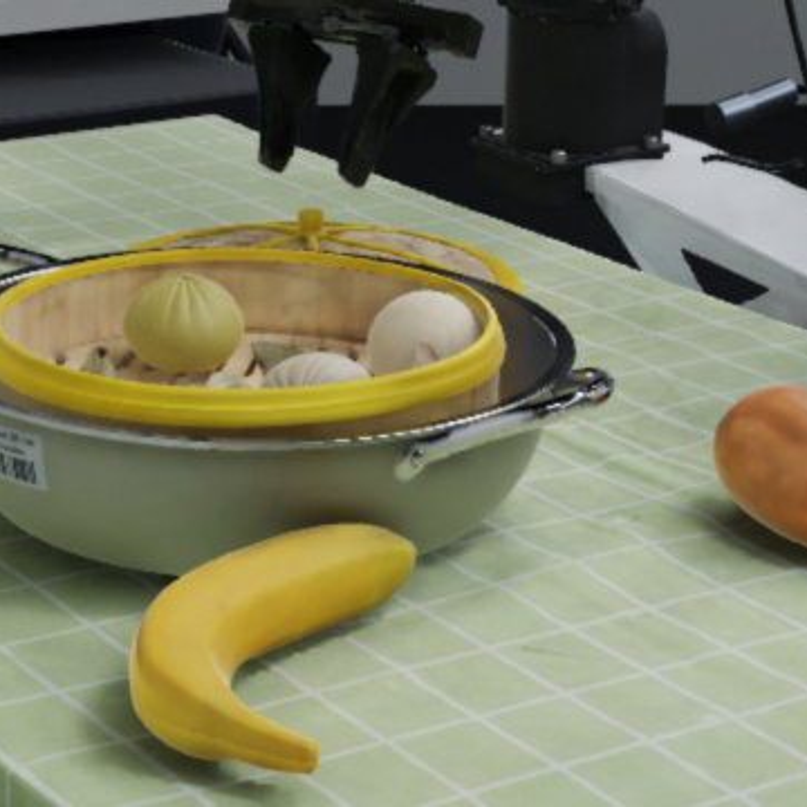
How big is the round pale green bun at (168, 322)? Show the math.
True size: about 5.3 cm
Endpoints: (121, 322), (243, 322)
Apparent size = 243 - 121 = 122 px
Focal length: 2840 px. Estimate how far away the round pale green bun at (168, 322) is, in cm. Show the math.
Depth = focal length * true size / apparent size = 2840 * 5.3 / 122 = 123.4 cm
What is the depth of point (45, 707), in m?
1.010
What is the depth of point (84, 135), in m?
1.847
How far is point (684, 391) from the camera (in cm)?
136.9
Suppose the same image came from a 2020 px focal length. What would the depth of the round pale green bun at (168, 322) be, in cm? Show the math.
Depth = focal length * true size / apparent size = 2020 * 5.3 / 122 = 87.8 cm
